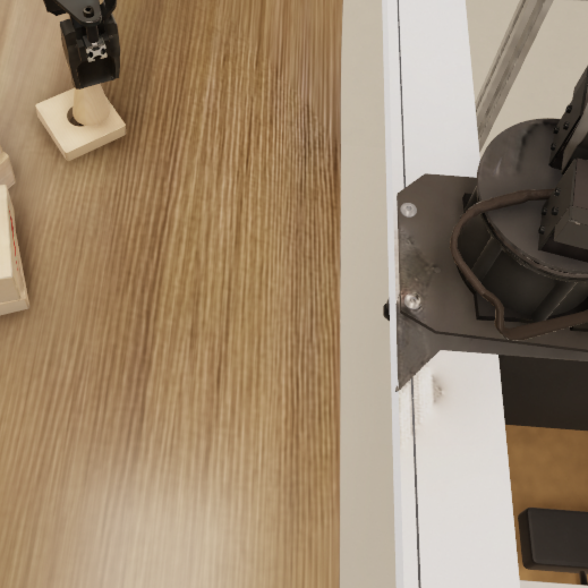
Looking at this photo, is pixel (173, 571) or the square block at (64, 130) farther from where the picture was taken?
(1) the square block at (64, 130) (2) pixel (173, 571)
(1)
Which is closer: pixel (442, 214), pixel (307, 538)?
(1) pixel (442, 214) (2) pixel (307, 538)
(2)
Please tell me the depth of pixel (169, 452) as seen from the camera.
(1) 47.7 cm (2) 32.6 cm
(1)
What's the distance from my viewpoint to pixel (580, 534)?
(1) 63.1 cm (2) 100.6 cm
(2)
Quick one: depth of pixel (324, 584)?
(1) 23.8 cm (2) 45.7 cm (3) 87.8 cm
(2)
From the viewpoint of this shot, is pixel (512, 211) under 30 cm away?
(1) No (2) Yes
(1)
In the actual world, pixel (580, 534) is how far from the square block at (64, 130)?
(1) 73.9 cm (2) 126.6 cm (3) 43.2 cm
(1)
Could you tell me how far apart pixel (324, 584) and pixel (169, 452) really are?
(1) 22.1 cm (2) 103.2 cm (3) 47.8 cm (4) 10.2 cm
(4)
